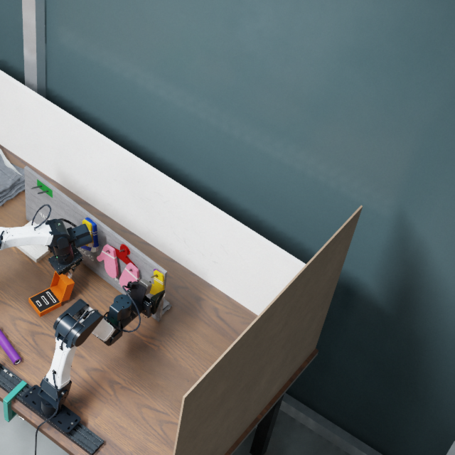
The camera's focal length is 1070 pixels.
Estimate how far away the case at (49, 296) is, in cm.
372.4
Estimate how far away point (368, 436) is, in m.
4.292
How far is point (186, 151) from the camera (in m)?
3.828
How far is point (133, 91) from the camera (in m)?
3.791
